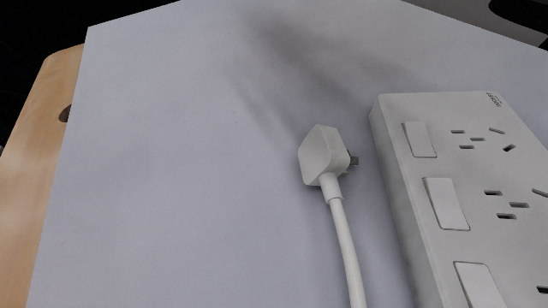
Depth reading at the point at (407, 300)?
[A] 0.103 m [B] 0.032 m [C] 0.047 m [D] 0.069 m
[A]
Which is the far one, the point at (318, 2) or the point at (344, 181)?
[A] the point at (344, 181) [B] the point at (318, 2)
[B]
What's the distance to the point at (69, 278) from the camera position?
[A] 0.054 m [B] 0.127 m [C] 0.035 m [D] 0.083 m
[B]
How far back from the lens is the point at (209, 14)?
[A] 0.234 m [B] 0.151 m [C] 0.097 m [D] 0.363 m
[D]
